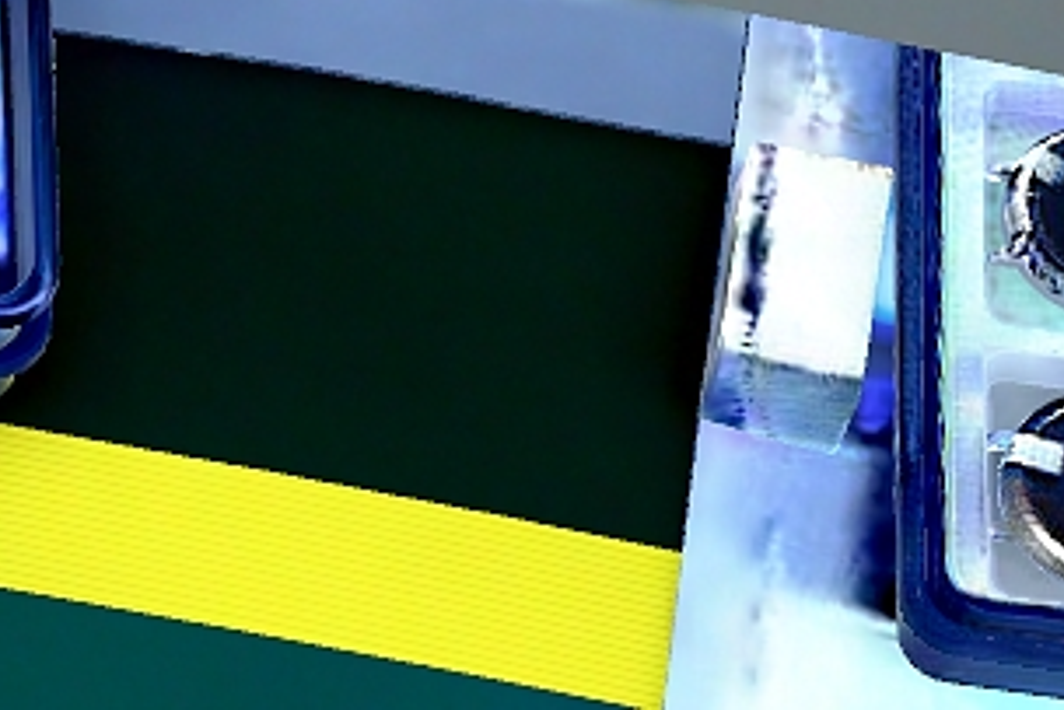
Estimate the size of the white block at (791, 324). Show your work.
True size ≈ 6.3 cm
Edges: (773, 439), (818, 154)
Size in pixels = √((818 − 773)² + (439 − 154)²) = 289 px
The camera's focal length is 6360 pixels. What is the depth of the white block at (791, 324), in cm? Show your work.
Depth = focal length × true size / size in pixels = 6360 × 6.3 / 289 = 138.6 cm
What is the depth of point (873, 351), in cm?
138.0
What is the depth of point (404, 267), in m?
1.384
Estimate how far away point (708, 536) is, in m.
1.353
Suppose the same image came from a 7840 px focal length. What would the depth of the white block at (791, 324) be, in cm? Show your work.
Depth = focal length × true size / size in pixels = 7840 × 6.3 / 289 = 170.9 cm
